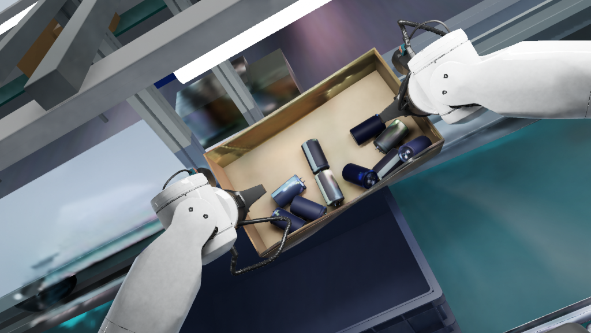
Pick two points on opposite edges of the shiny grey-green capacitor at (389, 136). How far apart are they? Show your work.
True size ≈ 6.9 cm
Edge pixels: (378, 149), (403, 123)
Apparent size = √((403 − 378)² + (149 − 123)²) = 36 px
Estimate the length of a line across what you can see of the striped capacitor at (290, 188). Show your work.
True size ≈ 6.2 cm
Edge pixels: (275, 201), (301, 180)
Apparent size = √((301 − 275)² + (201 − 180)²) = 33 px
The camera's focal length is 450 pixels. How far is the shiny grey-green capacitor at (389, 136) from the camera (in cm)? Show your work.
Distance = focal length × true size / apparent size = 450 × 6.9 / 36 = 86.2 cm
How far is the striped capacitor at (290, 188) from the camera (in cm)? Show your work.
Distance = focal length × true size / apparent size = 450 × 6.2 / 33 = 84.5 cm
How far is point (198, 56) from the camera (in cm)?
43.8
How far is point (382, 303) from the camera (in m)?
1.073
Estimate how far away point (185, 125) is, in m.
1.287
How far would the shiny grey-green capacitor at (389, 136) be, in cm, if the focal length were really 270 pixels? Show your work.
Distance = focal length × true size / apparent size = 270 × 6.9 / 36 = 51.8 cm
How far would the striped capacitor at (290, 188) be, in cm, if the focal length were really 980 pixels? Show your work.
Distance = focal length × true size / apparent size = 980 × 6.2 / 33 = 184.1 cm
